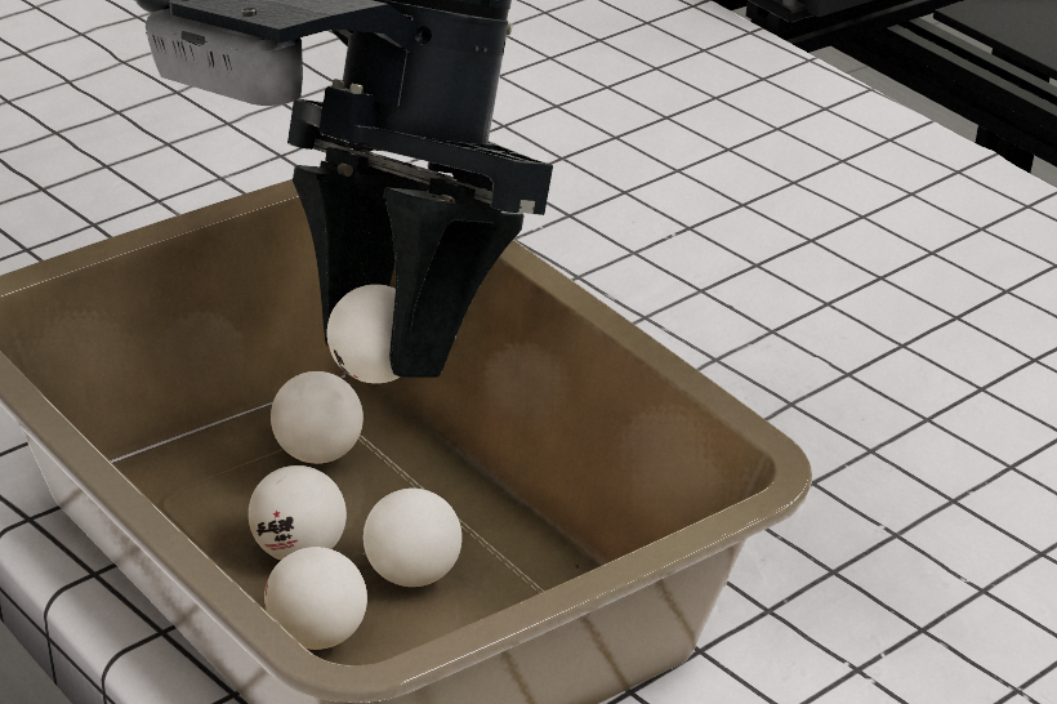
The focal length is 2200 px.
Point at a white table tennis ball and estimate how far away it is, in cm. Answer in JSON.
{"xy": [294, 509], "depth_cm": 87.2}
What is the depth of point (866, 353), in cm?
104.2
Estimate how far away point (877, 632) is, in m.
0.88
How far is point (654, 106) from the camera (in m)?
1.24
